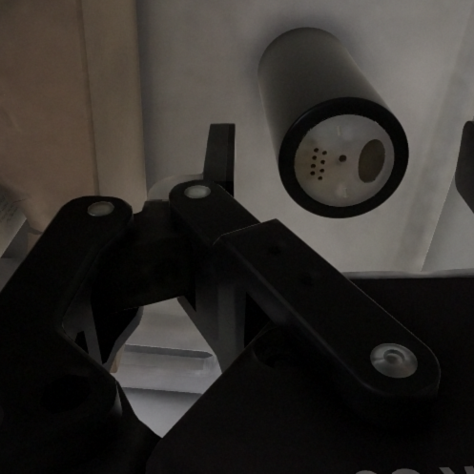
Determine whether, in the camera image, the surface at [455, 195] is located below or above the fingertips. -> below
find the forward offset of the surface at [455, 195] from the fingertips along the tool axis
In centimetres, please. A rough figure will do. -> approx. 12 cm
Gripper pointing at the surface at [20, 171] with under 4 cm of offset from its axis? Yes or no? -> no
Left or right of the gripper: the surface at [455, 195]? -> right
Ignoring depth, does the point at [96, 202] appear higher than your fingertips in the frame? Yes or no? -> no
